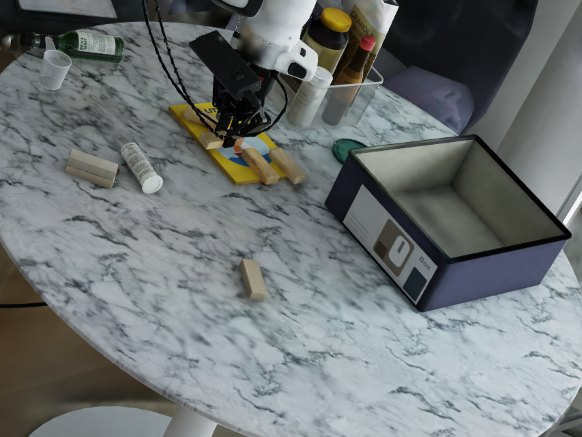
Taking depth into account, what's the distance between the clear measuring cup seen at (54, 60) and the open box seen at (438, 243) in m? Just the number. 0.70
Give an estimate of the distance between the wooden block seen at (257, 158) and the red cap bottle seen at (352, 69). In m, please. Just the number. 0.27
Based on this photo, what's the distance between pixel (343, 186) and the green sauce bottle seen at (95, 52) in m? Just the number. 0.47
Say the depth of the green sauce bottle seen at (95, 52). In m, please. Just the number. 2.79
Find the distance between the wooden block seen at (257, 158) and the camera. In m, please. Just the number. 2.74
